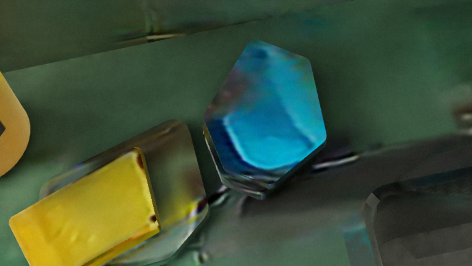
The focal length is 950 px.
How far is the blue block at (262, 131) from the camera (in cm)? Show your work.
Real span: about 13.1 cm
Edge pixels: (228, 187), (308, 59)
Apparent span = sqrt((308 - 228)^2 + (187 - 59)^2) = 151 px
Depth = focal length * real span / apparent span = 950 * 13.1 / 151 = 82.4 cm
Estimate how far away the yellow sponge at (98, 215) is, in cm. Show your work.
Real span: about 11.8 cm
Edge pixels: (25, 258), (151, 186)
Apparent span = sqrt((151 - 25)^2 + (258 - 186)^2) = 145 px
Depth = focal length * real span / apparent span = 950 * 11.8 / 145 = 77.3 cm
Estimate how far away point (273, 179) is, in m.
0.789
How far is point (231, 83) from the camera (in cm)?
82.3
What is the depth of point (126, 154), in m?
0.808
